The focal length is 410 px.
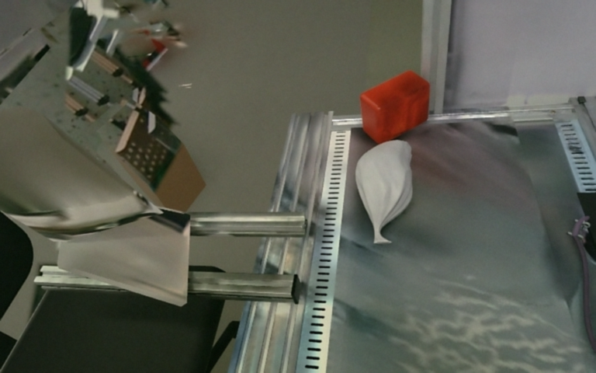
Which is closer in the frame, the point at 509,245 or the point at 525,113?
the point at 509,245

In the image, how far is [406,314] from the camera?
53.0 cm

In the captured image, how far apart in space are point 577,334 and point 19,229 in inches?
42.43

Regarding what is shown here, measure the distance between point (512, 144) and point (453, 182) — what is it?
0.13m

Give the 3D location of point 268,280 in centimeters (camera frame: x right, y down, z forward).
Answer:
(-4.1, 13.2, 56.8)

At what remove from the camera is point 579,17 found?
2.052 feet

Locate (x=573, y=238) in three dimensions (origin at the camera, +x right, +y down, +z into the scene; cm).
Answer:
(37.1, 7.1, 54.8)

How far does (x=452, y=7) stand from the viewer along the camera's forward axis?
64.4 centimetres

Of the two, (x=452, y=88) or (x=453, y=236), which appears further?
(x=452, y=88)

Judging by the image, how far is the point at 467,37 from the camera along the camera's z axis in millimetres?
677

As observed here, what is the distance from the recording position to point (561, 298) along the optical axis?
50.5cm

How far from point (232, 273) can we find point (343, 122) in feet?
1.30

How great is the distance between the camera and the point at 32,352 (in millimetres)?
879

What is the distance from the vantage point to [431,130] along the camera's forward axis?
740 mm

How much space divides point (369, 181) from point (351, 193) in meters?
0.06

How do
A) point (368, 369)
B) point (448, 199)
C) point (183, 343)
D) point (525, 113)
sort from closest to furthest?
point (368, 369) < point (448, 199) < point (525, 113) < point (183, 343)

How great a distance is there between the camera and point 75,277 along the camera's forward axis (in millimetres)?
639
